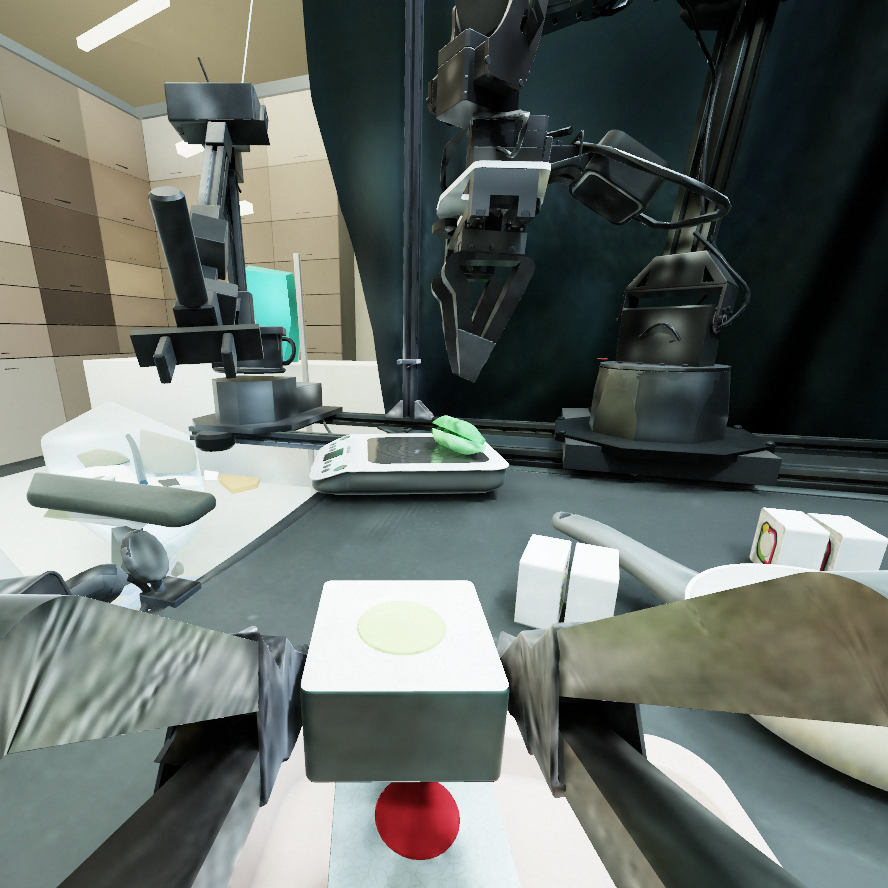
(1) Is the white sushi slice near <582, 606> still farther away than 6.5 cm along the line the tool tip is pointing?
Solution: yes
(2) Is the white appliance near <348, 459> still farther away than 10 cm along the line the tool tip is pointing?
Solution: yes
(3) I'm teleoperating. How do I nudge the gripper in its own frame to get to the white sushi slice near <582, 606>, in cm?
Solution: 9.1 to the right, 1.8 down and 12.2 forward
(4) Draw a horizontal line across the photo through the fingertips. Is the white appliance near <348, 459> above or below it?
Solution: above
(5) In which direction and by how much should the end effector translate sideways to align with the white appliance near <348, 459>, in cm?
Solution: 3.8 to the left
